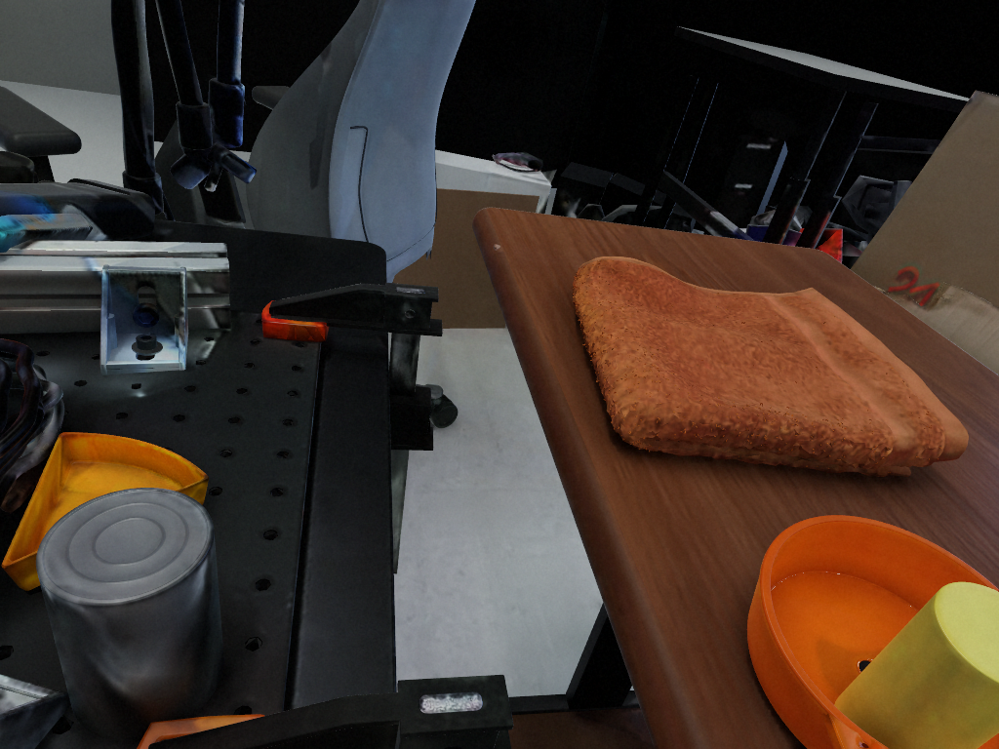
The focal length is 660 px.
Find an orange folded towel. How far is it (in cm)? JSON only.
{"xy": [793, 386], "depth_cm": 34.4}
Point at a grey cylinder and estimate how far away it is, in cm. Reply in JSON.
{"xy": [107, 577], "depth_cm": 17.2}
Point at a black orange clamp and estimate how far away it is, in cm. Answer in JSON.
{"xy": [407, 320], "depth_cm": 40.7}
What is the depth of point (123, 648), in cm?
17.5
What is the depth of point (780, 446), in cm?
30.5
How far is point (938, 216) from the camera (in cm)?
56.8
